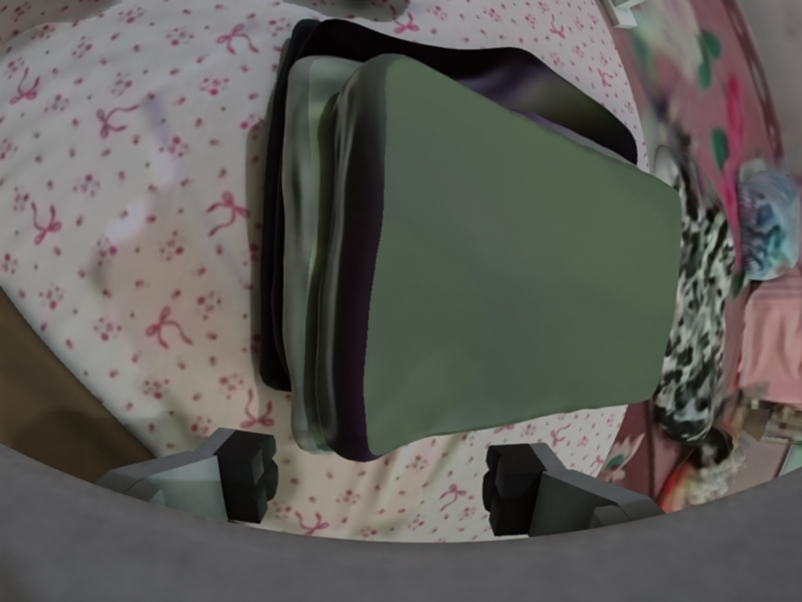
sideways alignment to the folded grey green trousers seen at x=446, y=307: Right by 1.0 inches.
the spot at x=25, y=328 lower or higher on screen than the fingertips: Higher.
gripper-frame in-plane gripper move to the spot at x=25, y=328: Left by 9.1 inches, then up by 0.7 inches.
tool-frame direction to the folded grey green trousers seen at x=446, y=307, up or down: Up.
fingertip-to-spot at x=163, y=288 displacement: Left by 5.5 inches, then up by 1.5 inches, then forward by 4.7 inches.
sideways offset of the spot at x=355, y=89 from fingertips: Left by 0.5 inches.
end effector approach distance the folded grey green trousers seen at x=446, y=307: 2.9 inches.
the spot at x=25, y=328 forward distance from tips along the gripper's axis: 2.8 inches.
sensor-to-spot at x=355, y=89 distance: 5.6 inches.
